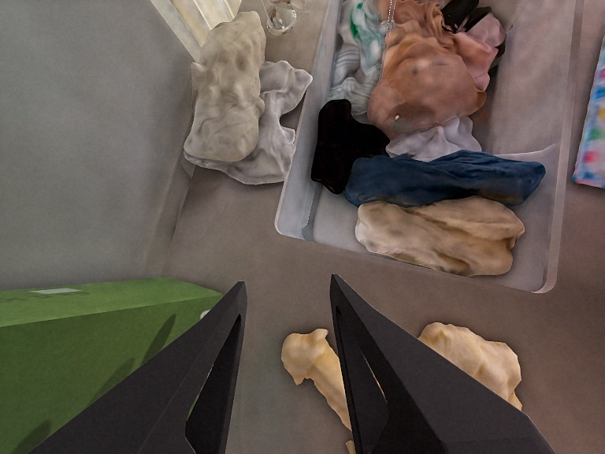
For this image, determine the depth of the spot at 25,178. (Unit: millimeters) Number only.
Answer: 178
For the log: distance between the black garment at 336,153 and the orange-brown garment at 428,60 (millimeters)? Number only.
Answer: 204
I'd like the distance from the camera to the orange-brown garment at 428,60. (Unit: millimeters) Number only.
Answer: 363
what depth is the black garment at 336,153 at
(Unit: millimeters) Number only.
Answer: 398
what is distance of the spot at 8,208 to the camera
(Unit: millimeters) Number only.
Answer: 173
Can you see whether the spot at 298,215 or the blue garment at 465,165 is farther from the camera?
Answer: spot at 298,215
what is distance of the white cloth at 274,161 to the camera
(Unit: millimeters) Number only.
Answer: 289
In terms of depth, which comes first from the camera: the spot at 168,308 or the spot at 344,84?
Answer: spot at 168,308
